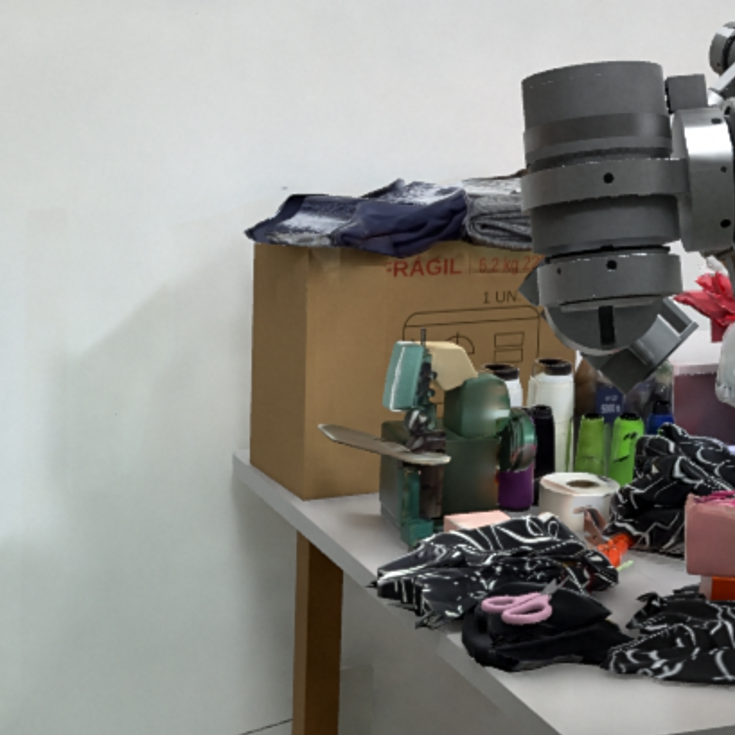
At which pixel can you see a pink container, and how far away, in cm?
[717, 550], 201.8 cm

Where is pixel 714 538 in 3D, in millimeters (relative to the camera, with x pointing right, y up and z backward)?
(375, -184, -2016)

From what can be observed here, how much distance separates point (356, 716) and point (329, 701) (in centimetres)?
17.8

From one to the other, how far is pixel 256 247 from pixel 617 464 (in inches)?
22.35

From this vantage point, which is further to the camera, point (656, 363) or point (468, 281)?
point (468, 281)

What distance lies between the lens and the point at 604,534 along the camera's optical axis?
230.0 cm

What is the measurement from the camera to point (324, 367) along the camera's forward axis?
2413mm

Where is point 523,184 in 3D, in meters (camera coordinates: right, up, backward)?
(0.118, 0.139, -1.404)

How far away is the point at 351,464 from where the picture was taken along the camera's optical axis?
2.46 meters

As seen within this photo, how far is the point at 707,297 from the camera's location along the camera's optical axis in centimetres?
251.9

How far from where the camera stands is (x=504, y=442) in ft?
7.73

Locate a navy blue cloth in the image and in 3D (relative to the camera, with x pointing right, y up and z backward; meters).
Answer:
(417, 214), at (0.066, 0.200, -2.421)

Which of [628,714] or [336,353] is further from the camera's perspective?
[336,353]

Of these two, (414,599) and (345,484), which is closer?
(414,599)

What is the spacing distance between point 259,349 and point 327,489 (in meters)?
0.23

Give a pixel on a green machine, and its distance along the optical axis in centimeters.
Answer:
[425,444], 225.6 centimeters

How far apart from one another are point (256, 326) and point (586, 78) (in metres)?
1.23

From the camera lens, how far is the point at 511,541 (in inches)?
84.28

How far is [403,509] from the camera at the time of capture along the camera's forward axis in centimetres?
224.7

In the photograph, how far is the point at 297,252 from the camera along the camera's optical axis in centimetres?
239.9
